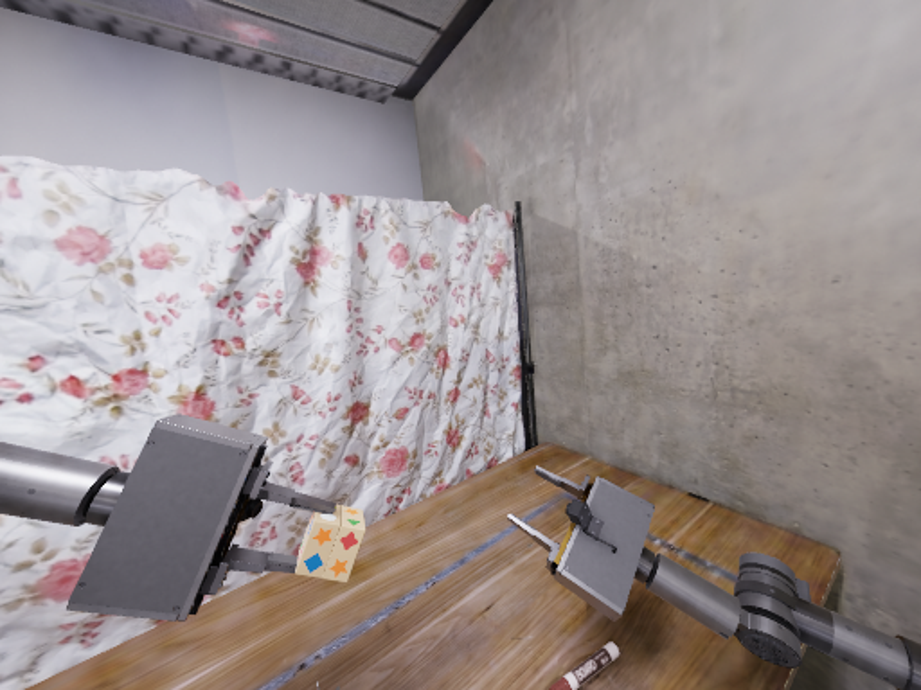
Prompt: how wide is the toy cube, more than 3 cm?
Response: Yes.

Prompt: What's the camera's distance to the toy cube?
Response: Roughly 32.4 cm.

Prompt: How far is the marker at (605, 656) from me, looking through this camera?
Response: Roughly 51.0 cm.

